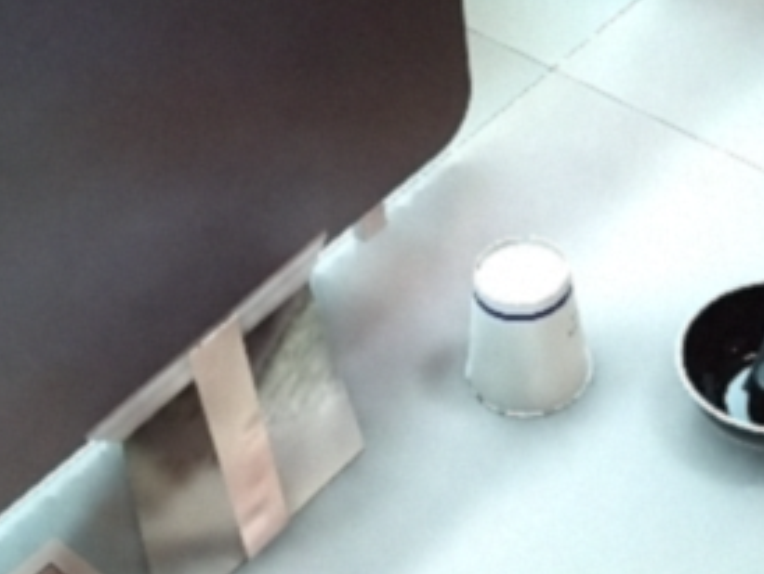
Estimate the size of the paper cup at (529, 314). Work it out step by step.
Real size ≈ 10.7 cm
Edge pixels: (529, 236), (529, 417)
Size in pixels = 417 − 236 = 181 px
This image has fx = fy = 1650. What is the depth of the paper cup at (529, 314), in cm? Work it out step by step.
Distance from the camera = focal length × real size / size in pixels = 1650 × 10.7 / 181 = 97.5 cm
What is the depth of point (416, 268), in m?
1.08
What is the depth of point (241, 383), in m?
0.86
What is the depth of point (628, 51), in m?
1.18
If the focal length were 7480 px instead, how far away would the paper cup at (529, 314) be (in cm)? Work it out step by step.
Distance from the camera = focal length × real size / size in pixels = 7480 × 10.7 / 181 = 442.2 cm
